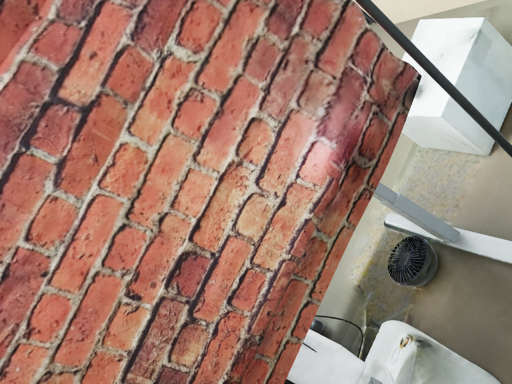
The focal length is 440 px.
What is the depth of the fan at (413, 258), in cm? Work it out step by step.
Physical size ≈ 20.5 cm
Edges: (413, 235), (413, 286)
Size in the image = 286 - 235 = 51 px
Distance from the camera = focal length * physical size / size in the image = 440 * 20.5 / 51 = 176.9 cm
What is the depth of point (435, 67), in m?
1.003
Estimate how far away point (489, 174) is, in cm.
171.1
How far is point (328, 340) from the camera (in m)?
1.910
